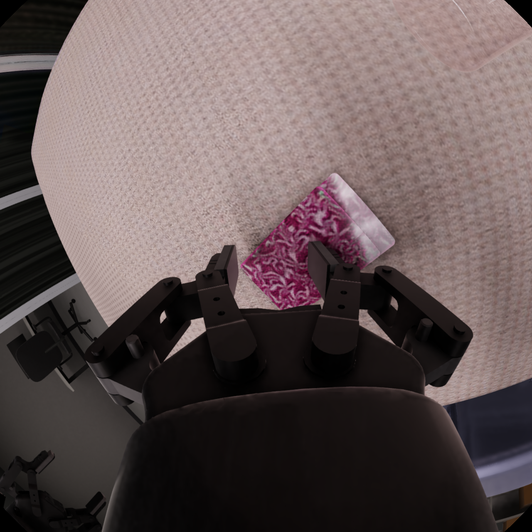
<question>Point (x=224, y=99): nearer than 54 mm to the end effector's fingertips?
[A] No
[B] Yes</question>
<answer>[A]</answer>
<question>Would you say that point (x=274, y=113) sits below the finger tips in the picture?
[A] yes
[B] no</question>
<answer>[B]</answer>
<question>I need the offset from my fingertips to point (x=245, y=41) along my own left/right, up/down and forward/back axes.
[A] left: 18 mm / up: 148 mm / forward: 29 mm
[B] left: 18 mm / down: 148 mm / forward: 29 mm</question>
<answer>[A]</answer>
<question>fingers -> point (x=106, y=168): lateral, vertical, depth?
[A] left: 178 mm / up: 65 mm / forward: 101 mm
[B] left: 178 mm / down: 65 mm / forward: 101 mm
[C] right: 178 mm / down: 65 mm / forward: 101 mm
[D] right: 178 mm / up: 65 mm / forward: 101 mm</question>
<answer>[A]</answer>
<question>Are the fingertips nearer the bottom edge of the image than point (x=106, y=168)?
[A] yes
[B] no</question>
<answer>[A]</answer>
